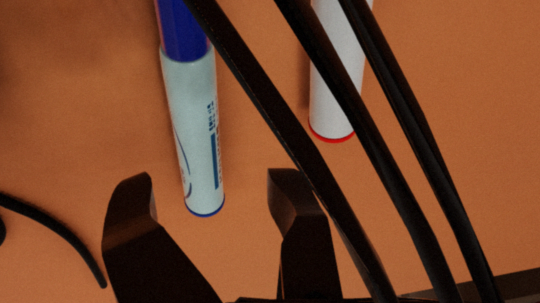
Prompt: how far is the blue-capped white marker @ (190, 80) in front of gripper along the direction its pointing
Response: 2.3 cm

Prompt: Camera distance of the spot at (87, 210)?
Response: 22.4 cm

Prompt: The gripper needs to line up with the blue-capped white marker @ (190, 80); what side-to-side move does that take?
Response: 0.8 cm left

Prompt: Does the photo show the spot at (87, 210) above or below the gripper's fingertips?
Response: below

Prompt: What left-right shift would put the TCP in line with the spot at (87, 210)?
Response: 6.7 cm left

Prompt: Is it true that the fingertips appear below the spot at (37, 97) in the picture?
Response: yes

